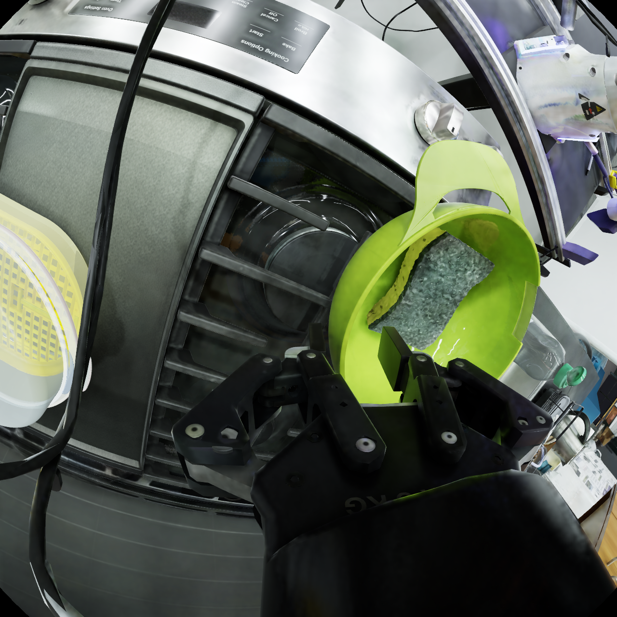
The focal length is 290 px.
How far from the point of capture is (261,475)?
6.5 cm

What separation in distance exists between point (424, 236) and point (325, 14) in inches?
9.48

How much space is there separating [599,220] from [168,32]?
2.106 feet

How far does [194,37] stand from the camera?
5.75 inches

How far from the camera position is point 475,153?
13.4 cm

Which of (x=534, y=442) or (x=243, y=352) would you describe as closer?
(x=534, y=442)

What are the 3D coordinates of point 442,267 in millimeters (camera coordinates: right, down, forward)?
(103, -31, 203)

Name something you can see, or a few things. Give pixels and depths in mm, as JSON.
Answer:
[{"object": "clear dish soap bottle", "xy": [536, 355], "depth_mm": 258}, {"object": "sponge", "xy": [458, 269], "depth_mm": 203}, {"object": "stove knob", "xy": [428, 125], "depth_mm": 211}, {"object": "grate", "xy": [267, 121], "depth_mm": 181}]

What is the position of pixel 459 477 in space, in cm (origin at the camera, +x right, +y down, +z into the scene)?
(4.2, 4.7, 6.2)

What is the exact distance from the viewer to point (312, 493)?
6.0 centimetres

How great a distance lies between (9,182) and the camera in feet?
0.451

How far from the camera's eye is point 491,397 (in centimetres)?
9.8

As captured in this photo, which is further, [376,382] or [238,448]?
[376,382]

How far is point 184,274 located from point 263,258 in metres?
0.089

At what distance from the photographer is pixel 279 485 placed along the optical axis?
62 mm

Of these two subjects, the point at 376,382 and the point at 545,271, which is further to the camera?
the point at 545,271

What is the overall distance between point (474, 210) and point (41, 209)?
330mm

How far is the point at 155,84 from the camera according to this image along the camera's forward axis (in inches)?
5.55
